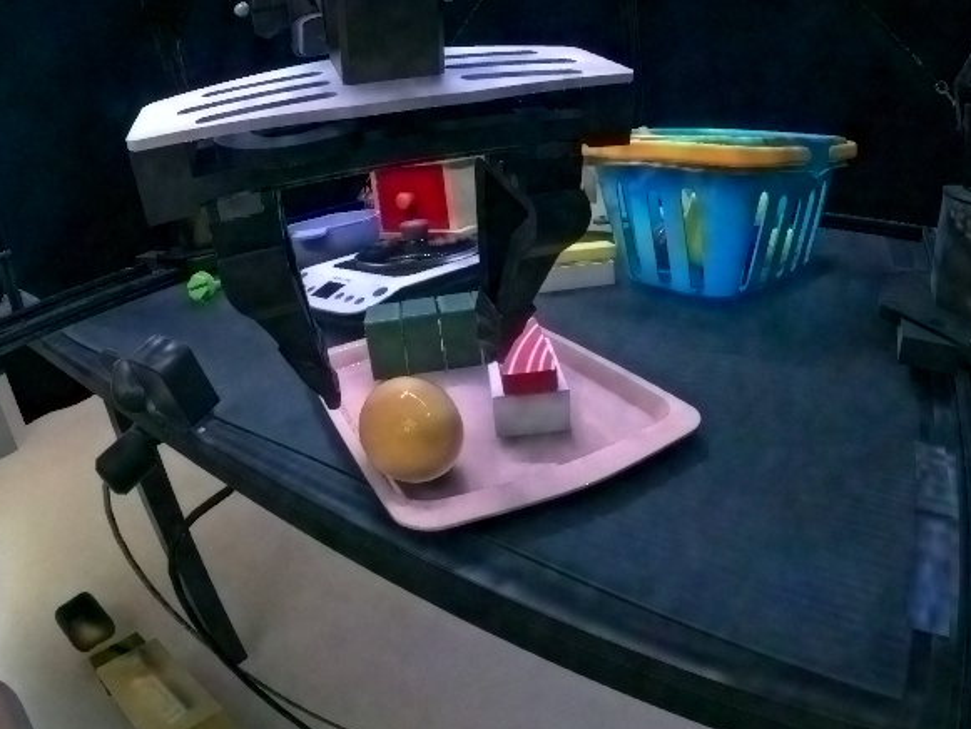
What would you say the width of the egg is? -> Close to 4.3 centimeters.
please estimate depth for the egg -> It's about 22.7 centimeters away.
